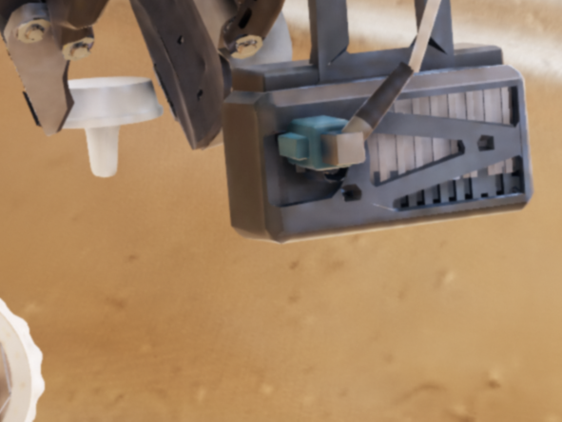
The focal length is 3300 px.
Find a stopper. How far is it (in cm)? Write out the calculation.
Position in the image: (115, 104)
Edge pixels: (112, 77), (112, 175)
Span in the image = 175 - 77 = 98 px
True span ≈ 2.6 cm
Distance = focal length · true span / span in the image = 3300 · 2.6 / 98 = 87.6 cm
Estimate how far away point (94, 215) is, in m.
1.024
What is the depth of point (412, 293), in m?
1.015
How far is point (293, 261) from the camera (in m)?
1.017
